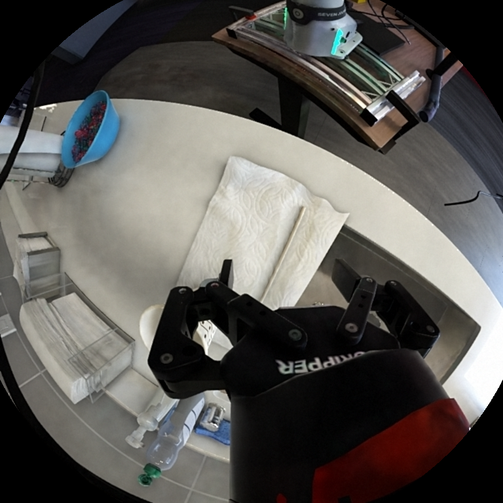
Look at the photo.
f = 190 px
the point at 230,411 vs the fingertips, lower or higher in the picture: lower
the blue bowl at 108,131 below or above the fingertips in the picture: above
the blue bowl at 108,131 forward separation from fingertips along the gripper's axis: 0.173m
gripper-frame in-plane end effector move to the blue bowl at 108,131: 0.294m to the left / 0.188m up
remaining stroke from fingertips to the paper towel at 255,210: 0.110m
